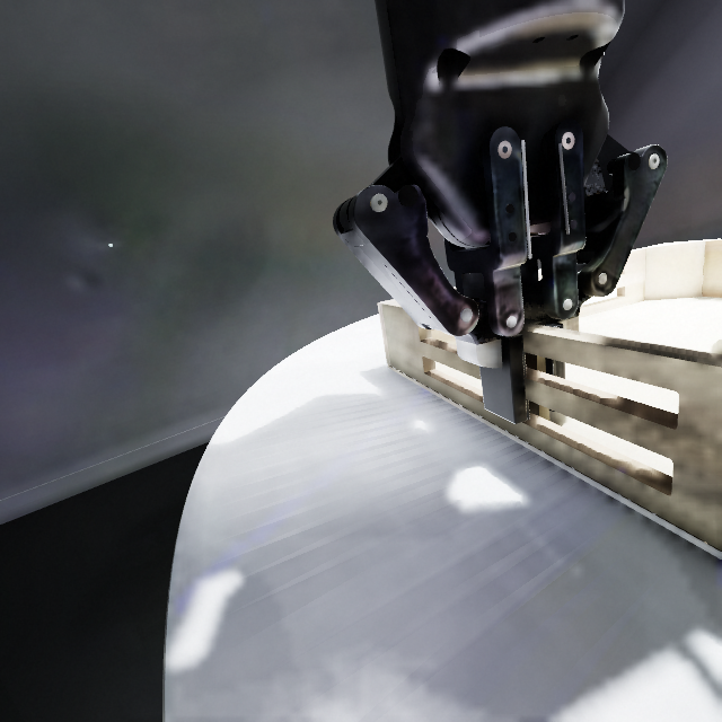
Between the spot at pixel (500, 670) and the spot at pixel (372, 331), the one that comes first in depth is the spot at pixel (500, 670).
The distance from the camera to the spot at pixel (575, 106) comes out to 14 cm.
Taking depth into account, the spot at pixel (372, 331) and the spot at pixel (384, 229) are 34 cm apart.
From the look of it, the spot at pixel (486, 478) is 15 cm from the camera.
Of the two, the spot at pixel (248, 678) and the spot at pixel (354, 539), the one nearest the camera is the spot at pixel (248, 678).
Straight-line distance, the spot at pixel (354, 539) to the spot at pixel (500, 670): 6 cm.
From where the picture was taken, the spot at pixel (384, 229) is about 12 cm away.
